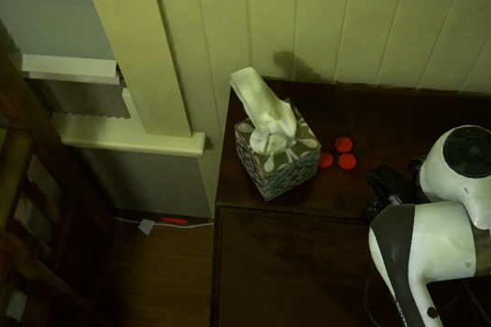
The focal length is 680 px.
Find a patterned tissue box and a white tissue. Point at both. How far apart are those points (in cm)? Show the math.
Patterned tissue box: at (282, 165), depth ≈ 114.8 cm
White tissue: at (255, 97), depth ≈ 113.7 cm
Offset in the image plane ≈ 12.3 cm
Depth offset = 114.8 - 113.7 = 1.1 cm
Distance = sqrt(offset in the image plane^2 + depth offset^2) = sqrt(12.3^2 + 1.1^2) = 12.3 cm
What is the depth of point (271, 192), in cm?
122.1
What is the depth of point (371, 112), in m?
1.316
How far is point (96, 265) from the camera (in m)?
2.249
